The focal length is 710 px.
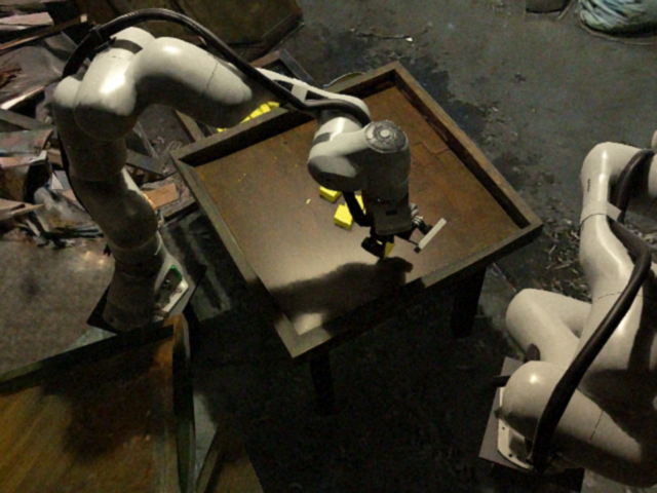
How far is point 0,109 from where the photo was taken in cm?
201.2

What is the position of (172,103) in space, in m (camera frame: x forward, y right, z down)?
(1.159, -0.252, -0.232)

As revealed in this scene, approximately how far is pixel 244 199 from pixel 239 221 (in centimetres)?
6.5

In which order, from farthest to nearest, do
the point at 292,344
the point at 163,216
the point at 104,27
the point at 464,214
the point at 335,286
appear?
the point at 163,216 > the point at 464,214 > the point at 335,286 > the point at 292,344 > the point at 104,27

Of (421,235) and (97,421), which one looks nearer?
(97,421)

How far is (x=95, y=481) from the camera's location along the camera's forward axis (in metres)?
1.355

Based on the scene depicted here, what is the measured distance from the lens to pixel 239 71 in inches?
46.50

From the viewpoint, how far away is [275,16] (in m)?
2.690

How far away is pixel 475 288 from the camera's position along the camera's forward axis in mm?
1748

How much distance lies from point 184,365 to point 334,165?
53.6 cm

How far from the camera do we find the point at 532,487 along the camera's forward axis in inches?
66.64

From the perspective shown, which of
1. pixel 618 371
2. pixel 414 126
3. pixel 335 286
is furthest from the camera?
pixel 414 126

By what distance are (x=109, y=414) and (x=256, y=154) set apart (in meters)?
0.676

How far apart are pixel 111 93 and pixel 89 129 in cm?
7.2

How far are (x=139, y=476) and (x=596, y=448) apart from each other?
2.799 ft

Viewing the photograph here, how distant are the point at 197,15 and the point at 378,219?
5.156 feet

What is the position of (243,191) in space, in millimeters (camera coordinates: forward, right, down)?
(1644, -195, -126)

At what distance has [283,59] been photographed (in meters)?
1.948

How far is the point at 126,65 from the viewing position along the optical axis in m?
1.167

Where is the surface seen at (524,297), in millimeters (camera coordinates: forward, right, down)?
(1242, 340, 88)

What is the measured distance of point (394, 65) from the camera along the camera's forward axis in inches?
71.21

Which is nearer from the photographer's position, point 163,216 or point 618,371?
point 618,371

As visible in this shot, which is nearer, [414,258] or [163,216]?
[414,258]
